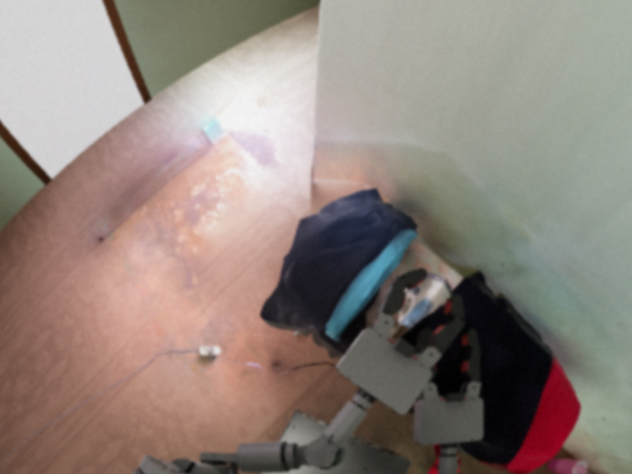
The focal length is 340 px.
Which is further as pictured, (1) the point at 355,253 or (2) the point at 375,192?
(2) the point at 375,192

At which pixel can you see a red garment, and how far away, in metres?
(556, 411), 0.778 metres

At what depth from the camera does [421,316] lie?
0.732 m

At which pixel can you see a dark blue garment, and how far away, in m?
(313,266), 0.939 m

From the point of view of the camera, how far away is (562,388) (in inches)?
32.06

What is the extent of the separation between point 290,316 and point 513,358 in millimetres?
685

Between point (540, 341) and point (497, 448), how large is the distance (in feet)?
1.221

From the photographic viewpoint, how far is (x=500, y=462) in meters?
0.775

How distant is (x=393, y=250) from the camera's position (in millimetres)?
927

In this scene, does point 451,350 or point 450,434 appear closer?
point 450,434

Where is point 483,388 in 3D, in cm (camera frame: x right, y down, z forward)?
(47.1, 43.4, 83.1)

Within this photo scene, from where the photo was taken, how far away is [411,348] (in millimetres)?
649

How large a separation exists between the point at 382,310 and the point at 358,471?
869mm

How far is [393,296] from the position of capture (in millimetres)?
714

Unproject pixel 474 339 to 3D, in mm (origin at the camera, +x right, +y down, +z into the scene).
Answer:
(417, 274, 817)

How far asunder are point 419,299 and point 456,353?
0.283 m

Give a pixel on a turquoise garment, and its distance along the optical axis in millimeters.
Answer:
(341,316), 879 millimeters

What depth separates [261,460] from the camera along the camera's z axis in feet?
2.048

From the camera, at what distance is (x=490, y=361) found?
34.02 inches

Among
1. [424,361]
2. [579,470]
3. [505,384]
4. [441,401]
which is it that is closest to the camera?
[424,361]
